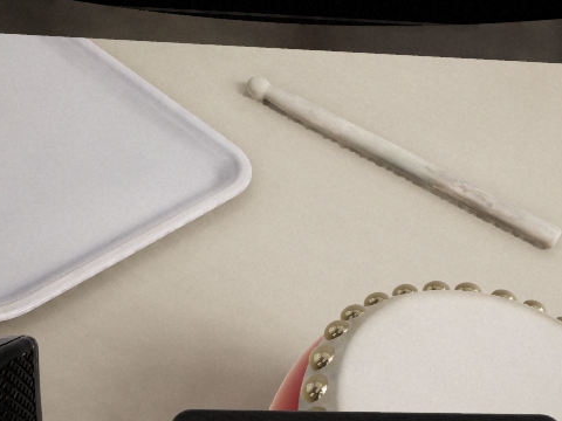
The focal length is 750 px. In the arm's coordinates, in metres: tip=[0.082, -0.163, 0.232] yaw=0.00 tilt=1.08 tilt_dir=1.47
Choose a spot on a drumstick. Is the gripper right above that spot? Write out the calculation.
Drumstick: pixel (478, 202)
Going straight down, the gripper lands: below the image
Error right in the image ≈ 0.145 m
Error up in the image ≈ 0.269 m
Image right, in the arm's axes = (cos(yaw), sin(yaw)) = (cos(0.00), sin(0.00)) = (1.000, 0.000)
Image up, in the arm's axes = (-sin(yaw), cos(yaw)) = (0.000, 1.000)
Move = error right × image right + error up × image up = 0.145 × (1.000, 0.000) + 0.269 × (0.000, 1.000) = (0.145, 0.269) m
Goal = tip + move = (0.082, -0.163) + (0.145, 0.269) = (0.227, 0.106) m
Distance to move = √(0.145² + 0.269²) = 0.306 m
Lined up (within 0.02 m)? 0.306 ≥ 0.02, so no
